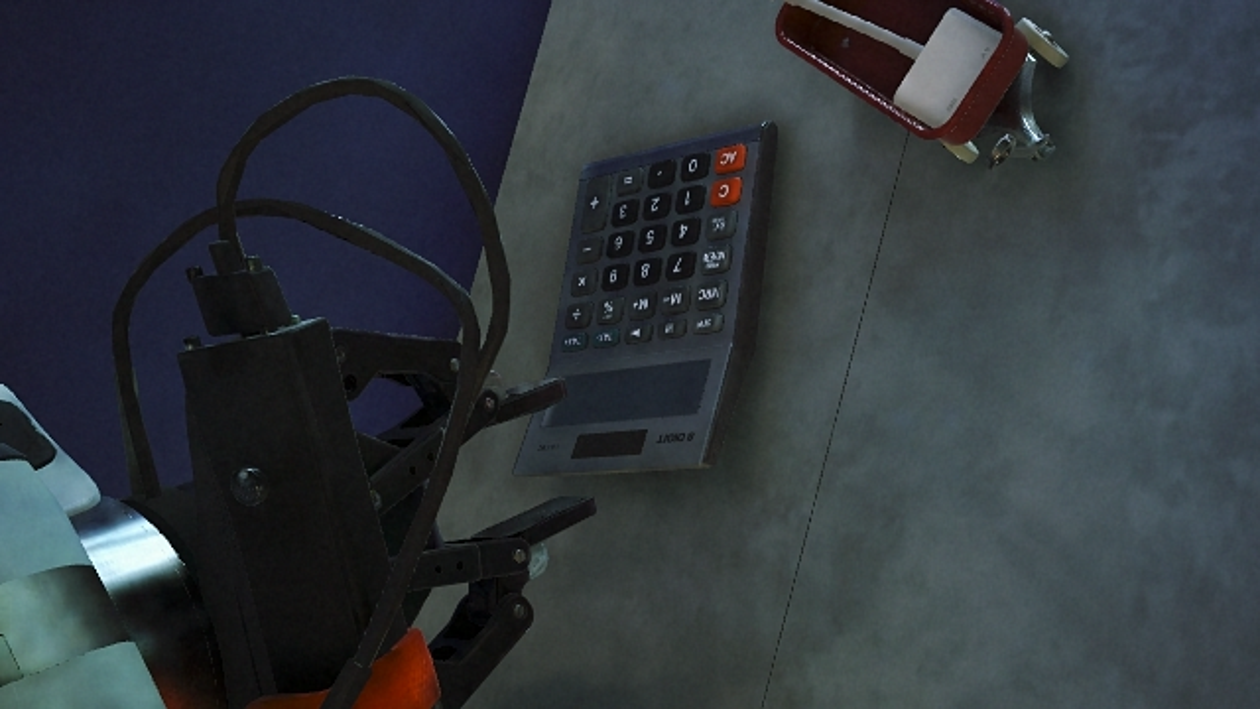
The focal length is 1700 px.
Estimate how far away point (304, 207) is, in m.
0.46
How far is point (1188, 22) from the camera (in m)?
0.55
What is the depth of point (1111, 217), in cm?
55.4
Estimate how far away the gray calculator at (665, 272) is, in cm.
69.0
